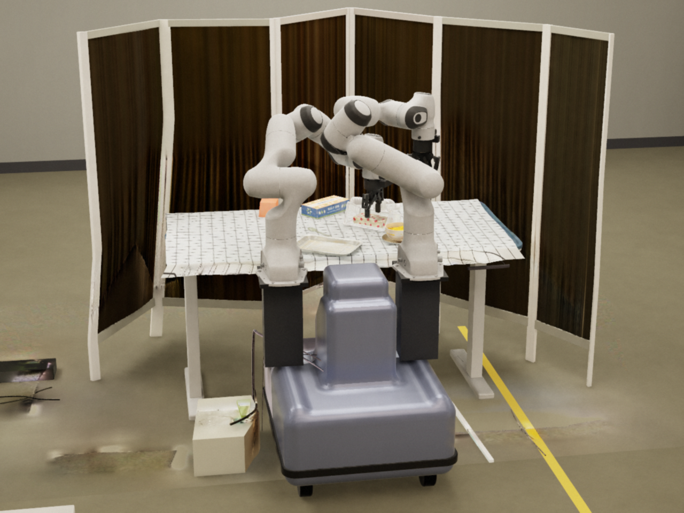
Range to the shallow rectangular tray at (328, 245), in metres? Answer: Approx. 4.53 metres.
How far from the camera would you say the dark rectangular block at (14, 368) is, in metres? Answer: Approx. 5.06 metres.
Quick one: depth of the surface at (147, 123), in metres? Answer: Approx. 5.00 metres.
I need the actual distance from the surface at (131, 302) to the dark rectangular block at (14, 368), not the on-screen one. Answer in metres. Answer: Approx. 0.58 metres.
